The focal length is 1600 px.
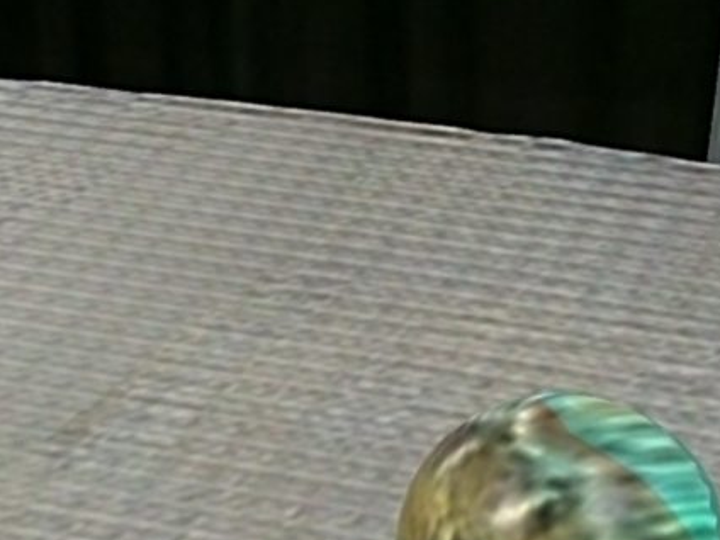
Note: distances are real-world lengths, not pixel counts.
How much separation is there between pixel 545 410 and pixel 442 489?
21mm

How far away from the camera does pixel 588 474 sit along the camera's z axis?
0.768 ft

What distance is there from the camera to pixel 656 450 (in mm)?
241

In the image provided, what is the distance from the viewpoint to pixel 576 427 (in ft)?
0.794

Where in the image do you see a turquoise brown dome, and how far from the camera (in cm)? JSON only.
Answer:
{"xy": [579, 510], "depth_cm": 23.0}

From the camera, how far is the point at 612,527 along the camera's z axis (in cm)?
22.9

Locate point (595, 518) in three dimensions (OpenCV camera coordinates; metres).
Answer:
(0.034, 0.036, 0.230)

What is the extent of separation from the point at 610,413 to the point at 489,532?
30 mm

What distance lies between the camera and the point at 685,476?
24.0cm

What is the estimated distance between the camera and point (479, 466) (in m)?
0.239

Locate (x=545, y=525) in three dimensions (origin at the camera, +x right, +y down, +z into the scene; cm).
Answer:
(2.7, 3.7, 23.0)

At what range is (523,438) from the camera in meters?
0.241

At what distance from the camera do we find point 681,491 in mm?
237
